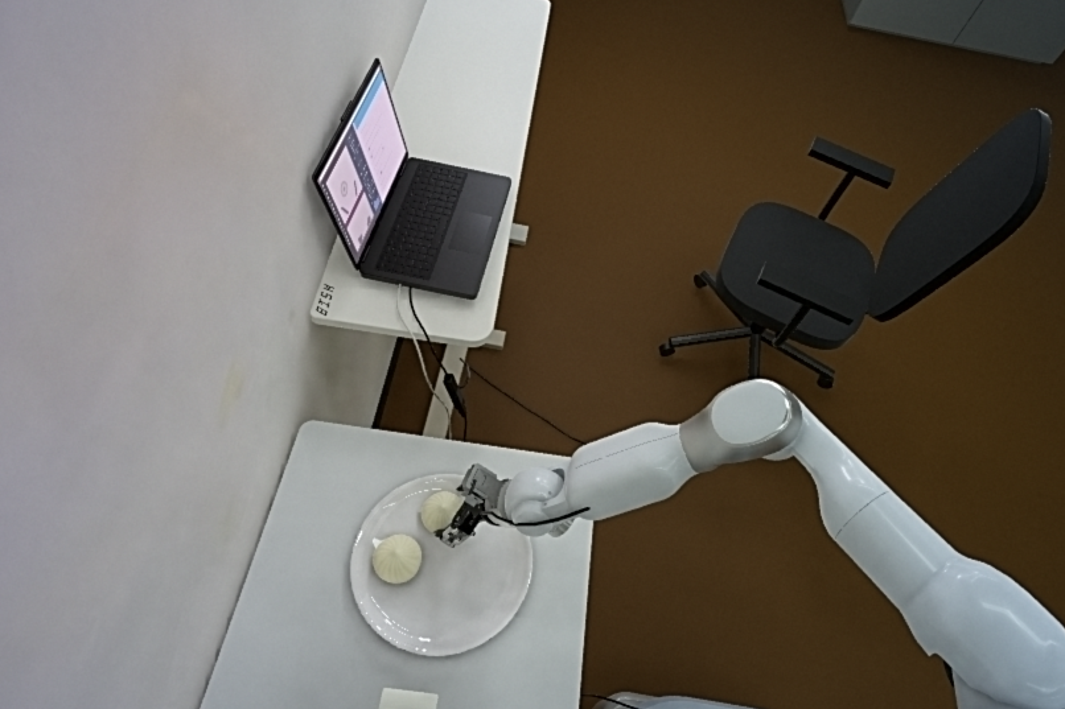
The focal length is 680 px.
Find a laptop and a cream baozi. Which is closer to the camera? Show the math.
Laptop: at (452, 234), depth ≈ 140.9 cm
Cream baozi: at (393, 557), depth ≈ 115.6 cm
Compare the depths: 115.6 < 140.9
Closer: cream baozi
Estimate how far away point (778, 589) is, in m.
2.044
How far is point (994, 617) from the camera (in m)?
0.650
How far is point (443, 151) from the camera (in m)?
1.561
